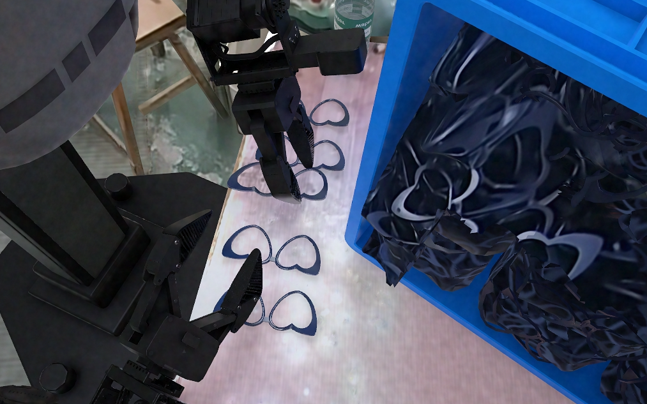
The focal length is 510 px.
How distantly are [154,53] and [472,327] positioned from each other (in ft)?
5.022

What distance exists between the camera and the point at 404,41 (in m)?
0.373

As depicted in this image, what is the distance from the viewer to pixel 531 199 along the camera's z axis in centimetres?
46.7

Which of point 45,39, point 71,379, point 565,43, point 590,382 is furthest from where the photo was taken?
point 71,379

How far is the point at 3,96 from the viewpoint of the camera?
0.329 metres

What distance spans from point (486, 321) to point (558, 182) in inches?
10.41

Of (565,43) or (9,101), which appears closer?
(565,43)

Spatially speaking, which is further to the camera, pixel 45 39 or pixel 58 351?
pixel 58 351

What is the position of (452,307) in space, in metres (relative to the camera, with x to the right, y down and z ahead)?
(0.174, 0.143, 0.681)

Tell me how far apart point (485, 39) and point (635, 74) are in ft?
0.527

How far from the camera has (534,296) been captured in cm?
54.8

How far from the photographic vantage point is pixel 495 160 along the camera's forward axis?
46.6 cm

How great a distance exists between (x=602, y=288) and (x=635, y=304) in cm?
2.9

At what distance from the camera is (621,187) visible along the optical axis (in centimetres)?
43.9

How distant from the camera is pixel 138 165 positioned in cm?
151.1

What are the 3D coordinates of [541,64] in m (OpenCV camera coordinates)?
(0.202, -0.127, 0.467)

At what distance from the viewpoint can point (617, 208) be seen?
0.446 metres
